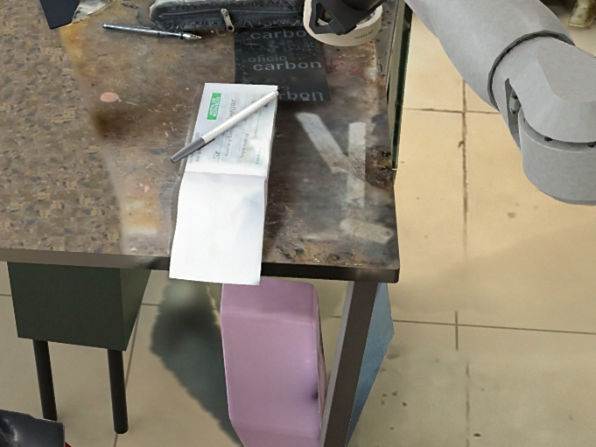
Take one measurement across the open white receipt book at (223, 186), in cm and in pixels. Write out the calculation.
Actual size ≈ 9.9 cm
Edges: (182, 182), (267, 191)
Size in the image = √((267 − 182)² + (191 − 182)²) = 85 px
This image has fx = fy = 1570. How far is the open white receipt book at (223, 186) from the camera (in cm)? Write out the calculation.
Depth = focal length × actual size ÷ size in the image = 1570 × 9.9 ÷ 85 = 182.9 cm
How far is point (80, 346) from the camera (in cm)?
315.9
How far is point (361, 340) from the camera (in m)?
1.905
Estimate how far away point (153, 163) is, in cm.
185.7
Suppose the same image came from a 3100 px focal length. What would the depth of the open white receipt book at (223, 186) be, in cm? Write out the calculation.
Depth = focal length × actual size ÷ size in the image = 3100 × 9.9 ÷ 85 = 361.1 cm
